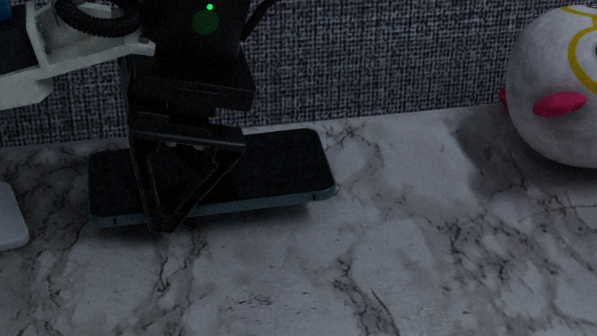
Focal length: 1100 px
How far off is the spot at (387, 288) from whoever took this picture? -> Approximately 0.60 m
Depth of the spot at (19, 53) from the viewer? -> Approximately 0.58 m
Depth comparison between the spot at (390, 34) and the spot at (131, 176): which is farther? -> The spot at (390, 34)
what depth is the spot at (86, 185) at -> Approximately 0.68 m
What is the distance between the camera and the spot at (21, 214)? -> Approximately 0.64 m
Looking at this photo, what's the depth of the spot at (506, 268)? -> Approximately 0.62 m
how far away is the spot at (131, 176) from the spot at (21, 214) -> Approximately 0.07 m
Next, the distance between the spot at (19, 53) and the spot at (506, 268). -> Approximately 0.29 m
